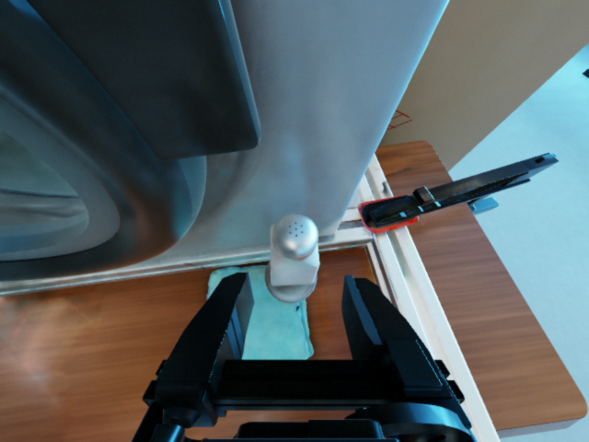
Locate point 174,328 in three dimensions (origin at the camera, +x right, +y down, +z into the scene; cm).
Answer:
(-13.4, 11.9, 20.3)

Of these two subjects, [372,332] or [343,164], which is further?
[343,164]

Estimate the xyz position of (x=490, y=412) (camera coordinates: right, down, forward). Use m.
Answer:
(0.177, 0.172, 0.164)

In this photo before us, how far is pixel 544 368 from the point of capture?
17.4 cm

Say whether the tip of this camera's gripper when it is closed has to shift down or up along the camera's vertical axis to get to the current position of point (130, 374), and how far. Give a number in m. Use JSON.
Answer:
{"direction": "down", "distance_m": 0.121}

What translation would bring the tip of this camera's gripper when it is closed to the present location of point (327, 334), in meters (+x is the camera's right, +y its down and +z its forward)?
(0.034, 0.085, 0.093)

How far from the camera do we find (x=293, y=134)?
74mm

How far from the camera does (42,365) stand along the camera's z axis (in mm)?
194

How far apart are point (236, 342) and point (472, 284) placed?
264mm

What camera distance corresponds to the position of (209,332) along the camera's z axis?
64 mm

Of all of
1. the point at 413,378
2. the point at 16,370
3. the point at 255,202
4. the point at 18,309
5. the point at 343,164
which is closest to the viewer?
the point at 413,378

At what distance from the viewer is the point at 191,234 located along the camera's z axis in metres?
0.148

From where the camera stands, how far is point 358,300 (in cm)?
8.0

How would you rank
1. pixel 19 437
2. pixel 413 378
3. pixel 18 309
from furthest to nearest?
pixel 18 309, pixel 19 437, pixel 413 378

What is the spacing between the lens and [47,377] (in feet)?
0.620

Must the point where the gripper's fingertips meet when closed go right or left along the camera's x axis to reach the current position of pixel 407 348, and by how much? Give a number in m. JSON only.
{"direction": "right", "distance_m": 0.035}

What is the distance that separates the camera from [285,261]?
0.103 m

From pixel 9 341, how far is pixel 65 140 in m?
0.349

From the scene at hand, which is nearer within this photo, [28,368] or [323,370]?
[323,370]

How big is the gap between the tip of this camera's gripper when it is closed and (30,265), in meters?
0.162

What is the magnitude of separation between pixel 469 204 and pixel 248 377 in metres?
0.343

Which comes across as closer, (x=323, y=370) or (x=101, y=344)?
(x=323, y=370)

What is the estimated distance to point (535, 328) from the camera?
188mm

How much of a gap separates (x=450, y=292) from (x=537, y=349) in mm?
84

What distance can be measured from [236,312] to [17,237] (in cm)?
14.2

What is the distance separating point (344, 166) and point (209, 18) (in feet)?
0.261

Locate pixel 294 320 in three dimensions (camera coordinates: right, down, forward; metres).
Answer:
(0.000, 0.105, 0.192)
